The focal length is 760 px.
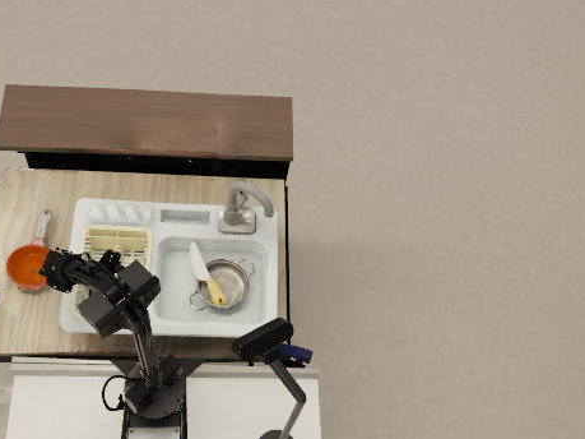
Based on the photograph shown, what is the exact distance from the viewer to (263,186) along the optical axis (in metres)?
1.62

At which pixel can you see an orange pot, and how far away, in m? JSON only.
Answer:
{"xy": [27, 266], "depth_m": 1.464}

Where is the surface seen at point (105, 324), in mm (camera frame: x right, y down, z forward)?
(-246, 138, 993)

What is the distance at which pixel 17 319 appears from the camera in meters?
1.42

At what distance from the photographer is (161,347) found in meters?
1.43

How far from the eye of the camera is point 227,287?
1468 mm

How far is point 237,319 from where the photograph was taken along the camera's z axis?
4.729 feet

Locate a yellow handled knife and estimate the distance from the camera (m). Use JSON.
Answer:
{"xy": [217, 292], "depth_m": 1.438}

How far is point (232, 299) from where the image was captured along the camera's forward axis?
4.786ft

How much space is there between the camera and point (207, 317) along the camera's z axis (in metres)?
1.44

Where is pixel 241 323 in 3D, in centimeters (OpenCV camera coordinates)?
(-9.3, 18.9, 138.0)

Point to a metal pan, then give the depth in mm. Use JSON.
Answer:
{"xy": [227, 269], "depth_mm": 1485}

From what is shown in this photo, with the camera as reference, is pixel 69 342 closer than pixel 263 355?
No

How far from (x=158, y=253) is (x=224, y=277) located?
139mm

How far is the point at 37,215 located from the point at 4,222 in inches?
2.57

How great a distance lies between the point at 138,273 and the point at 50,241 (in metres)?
0.54

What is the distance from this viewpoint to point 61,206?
60.60 inches

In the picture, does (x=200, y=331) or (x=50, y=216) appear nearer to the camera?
(x=200, y=331)

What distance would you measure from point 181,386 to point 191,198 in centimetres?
45.2

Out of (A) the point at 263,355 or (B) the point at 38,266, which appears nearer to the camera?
(A) the point at 263,355
